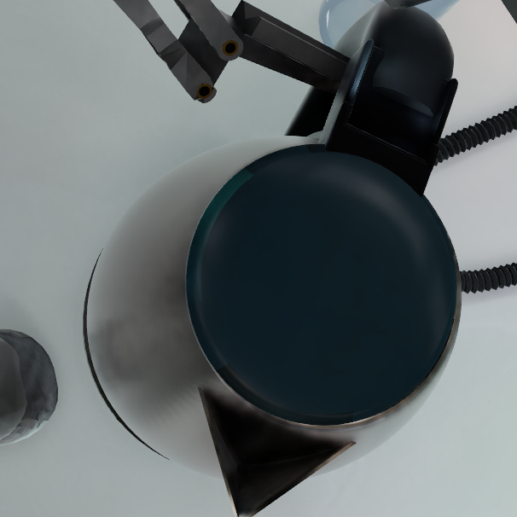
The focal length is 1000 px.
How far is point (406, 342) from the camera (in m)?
0.339
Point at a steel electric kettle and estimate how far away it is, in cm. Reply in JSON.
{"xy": [228, 342], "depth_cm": 31.9}
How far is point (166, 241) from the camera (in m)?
0.355
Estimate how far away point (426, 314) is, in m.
0.343
